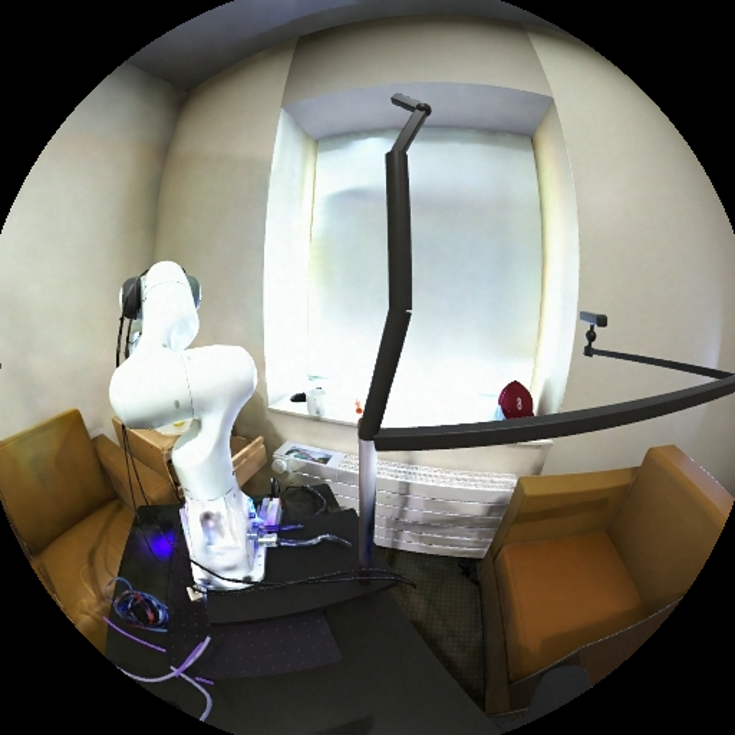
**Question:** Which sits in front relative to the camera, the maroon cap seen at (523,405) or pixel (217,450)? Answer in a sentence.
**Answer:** Looking at the maroon cap seen at (523,405) and pixel (217,450), what sits nearer the lens is pixel (217,450).

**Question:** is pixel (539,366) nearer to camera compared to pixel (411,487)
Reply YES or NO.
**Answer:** NO

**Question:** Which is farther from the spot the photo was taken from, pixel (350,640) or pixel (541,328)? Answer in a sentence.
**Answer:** Of pixel (350,640) and pixel (541,328), the camera is farther from pixel (541,328).

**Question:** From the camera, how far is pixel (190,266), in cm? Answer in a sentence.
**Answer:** Looking through the camera, pixel (190,266) is about 114.0cm away.

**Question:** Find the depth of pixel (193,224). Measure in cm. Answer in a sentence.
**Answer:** Pixel (193,224) appears at a camera distance of 108.1cm.

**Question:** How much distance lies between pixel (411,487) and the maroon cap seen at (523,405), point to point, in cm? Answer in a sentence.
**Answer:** Pixel (411,487) and the maroon cap seen at (523,405) are 56.2cm apart.

